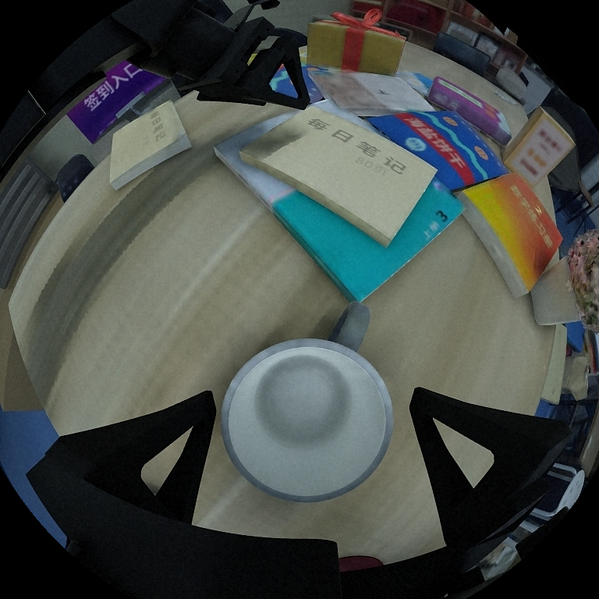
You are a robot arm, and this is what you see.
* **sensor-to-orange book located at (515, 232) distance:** 0.21 meters
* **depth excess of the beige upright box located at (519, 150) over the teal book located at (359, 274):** 0.04 meters
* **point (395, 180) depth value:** 0.21 meters
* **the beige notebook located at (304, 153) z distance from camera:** 0.22 meters
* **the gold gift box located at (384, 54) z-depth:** 0.28 meters
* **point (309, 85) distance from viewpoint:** 0.30 meters
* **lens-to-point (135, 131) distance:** 0.27 meters
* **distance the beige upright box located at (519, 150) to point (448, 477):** 0.54 meters
